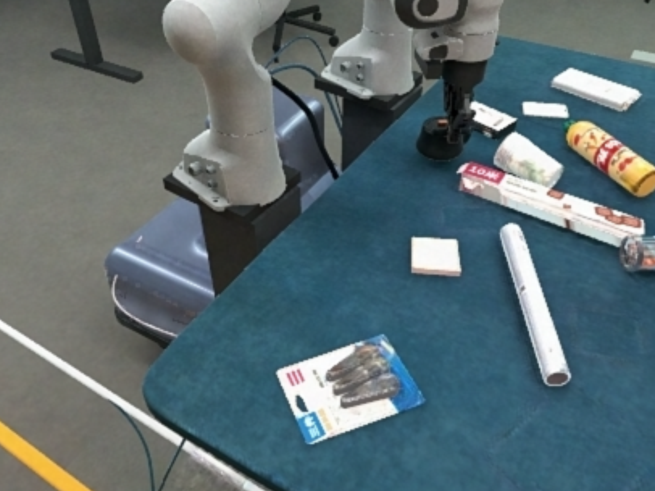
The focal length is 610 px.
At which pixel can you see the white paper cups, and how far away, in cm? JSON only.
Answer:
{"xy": [520, 147], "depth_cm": 116.6}

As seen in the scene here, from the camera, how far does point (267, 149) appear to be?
1.065 meters

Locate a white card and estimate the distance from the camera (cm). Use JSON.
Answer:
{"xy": [552, 112], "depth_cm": 138.9}

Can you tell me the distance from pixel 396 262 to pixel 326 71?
2.184 ft

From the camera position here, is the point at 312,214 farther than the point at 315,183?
No

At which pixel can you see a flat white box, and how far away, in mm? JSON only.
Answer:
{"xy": [586, 81], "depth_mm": 1465}

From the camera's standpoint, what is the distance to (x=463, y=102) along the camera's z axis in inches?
41.82

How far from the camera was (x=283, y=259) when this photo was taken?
102.9 centimetres

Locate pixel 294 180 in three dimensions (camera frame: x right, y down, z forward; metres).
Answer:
(-0.064, -0.126, 1.176)

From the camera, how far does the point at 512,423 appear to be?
79.6 cm

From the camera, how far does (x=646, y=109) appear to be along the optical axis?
140.8 cm

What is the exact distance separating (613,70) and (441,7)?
827 mm

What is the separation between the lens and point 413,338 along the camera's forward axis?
0.902 meters

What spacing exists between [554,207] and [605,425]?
0.410 metres

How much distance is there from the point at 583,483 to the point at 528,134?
0.797 m

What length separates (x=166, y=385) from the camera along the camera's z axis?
837 mm

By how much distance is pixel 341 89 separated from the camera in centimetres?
144.3

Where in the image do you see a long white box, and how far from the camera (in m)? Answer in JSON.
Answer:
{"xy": [554, 209], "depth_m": 1.073}

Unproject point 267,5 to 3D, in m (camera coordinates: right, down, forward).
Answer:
(-0.092, -0.362, 0.927)

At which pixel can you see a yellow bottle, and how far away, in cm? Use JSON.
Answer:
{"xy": [618, 160], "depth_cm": 116.1}

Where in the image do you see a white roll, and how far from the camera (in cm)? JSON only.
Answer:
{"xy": [547, 331], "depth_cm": 86.6}

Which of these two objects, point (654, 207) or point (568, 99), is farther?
point (568, 99)

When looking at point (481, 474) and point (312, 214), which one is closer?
point (481, 474)
